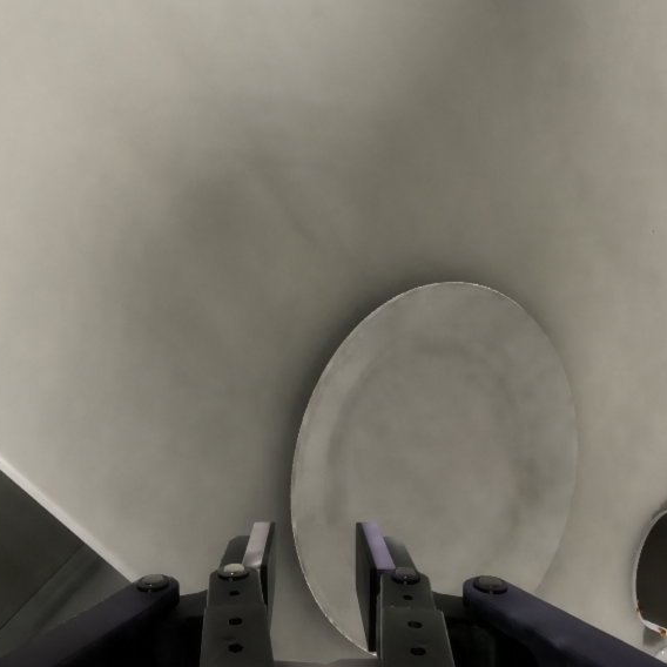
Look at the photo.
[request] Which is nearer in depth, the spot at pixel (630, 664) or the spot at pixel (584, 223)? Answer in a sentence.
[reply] Looking at the spot at pixel (630, 664) and the spot at pixel (584, 223), the camera sits closer to the spot at pixel (630, 664).
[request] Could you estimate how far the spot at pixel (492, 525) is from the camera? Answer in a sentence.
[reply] The spot at pixel (492, 525) appears at a camera distance of 324 millimeters.
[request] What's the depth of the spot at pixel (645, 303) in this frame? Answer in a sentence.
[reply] From the lens, the spot at pixel (645, 303) is about 412 millimeters away.
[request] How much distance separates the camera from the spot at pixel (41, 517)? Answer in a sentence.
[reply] The camera depth at the spot at pixel (41, 517) is 379 millimeters.
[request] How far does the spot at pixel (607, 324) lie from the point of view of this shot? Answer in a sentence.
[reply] From the look of it, the spot at pixel (607, 324) is 389 millimeters from the camera.
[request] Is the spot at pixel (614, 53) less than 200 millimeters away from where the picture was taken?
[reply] No
